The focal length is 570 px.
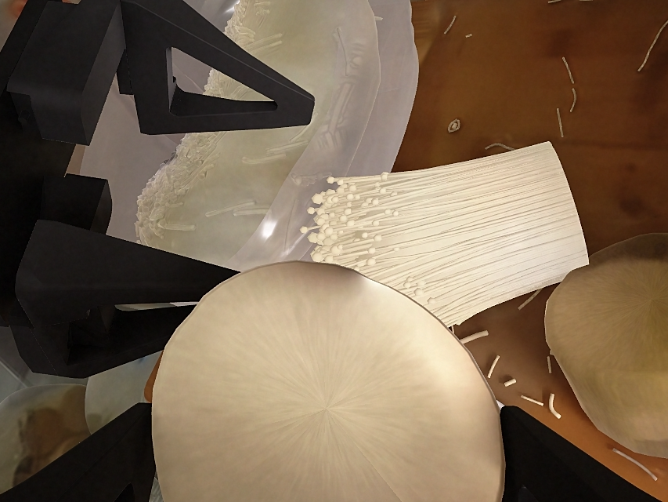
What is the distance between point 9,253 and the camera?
0.623 ft

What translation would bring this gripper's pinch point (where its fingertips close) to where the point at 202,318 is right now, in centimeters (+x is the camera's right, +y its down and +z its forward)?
(-2.5, -2.2, 0.4)

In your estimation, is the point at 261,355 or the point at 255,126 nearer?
the point at 261,355

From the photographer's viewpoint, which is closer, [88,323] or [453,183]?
[88,323]

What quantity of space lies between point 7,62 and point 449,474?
0.560 ft

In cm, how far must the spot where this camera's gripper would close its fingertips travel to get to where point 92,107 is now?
13.5

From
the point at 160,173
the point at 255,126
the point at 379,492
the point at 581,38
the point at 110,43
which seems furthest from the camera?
the point at 160,173

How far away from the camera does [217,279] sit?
0.17 metres

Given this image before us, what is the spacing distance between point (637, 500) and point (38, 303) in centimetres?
13.4

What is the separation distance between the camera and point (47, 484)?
7.6 cm

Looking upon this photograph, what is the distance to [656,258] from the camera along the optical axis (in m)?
0.24

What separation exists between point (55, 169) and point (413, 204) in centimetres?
15.1

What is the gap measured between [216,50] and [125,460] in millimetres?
162

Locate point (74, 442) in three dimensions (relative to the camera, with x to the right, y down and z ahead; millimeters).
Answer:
(-346, 255, 761)

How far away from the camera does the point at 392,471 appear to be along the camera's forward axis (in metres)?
0.10

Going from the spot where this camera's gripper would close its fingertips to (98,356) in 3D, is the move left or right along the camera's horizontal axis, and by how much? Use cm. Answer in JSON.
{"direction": "left", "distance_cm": 7.3}

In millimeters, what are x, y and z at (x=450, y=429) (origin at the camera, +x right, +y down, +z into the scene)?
(22, 33, 106)

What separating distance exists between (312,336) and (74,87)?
0.12 metres

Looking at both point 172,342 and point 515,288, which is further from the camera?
point 515,288

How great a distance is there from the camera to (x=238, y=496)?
9.8 cm

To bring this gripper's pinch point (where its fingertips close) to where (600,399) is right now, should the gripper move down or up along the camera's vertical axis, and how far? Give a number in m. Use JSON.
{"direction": "down", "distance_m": 0.024}

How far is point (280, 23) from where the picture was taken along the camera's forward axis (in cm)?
38.5

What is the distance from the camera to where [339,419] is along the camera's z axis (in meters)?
0.11

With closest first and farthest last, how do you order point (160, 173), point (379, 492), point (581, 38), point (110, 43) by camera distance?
1. point (379, 492)
2. point (110, 43)
3. point (581, 38)
4. point (160, 173)

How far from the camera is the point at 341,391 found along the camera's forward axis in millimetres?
109

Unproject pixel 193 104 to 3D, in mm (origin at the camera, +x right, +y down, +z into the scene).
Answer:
(-61, -63, 247)

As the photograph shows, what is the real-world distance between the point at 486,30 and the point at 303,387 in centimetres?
35.3
